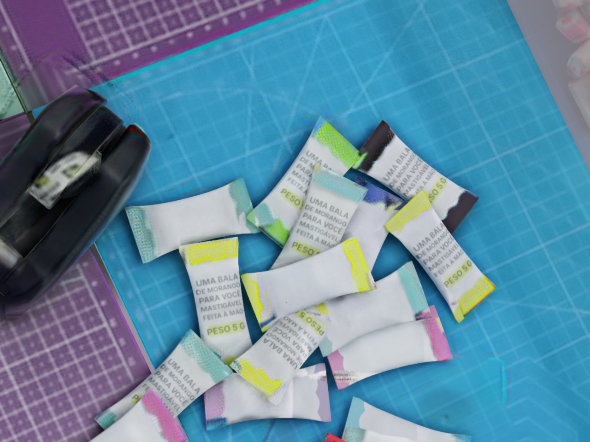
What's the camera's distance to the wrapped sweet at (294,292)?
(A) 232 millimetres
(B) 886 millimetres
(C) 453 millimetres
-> (B) 886 millimetres
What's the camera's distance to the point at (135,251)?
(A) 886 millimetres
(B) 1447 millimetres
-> (A) 886 millimetres
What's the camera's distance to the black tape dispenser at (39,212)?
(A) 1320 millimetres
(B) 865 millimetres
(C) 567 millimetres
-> (B) 865 millimetres
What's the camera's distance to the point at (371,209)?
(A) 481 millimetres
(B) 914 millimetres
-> (B) 914 millimetres
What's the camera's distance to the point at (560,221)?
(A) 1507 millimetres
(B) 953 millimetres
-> (B) 953 millimetres
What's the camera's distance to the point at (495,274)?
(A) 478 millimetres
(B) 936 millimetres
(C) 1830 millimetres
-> (B) 936 millimetres
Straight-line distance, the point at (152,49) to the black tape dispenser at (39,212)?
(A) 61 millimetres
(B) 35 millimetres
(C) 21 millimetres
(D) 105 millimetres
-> (D) 105 millimetres
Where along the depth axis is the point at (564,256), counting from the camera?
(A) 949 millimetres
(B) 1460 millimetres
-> (A) 949 millimetres
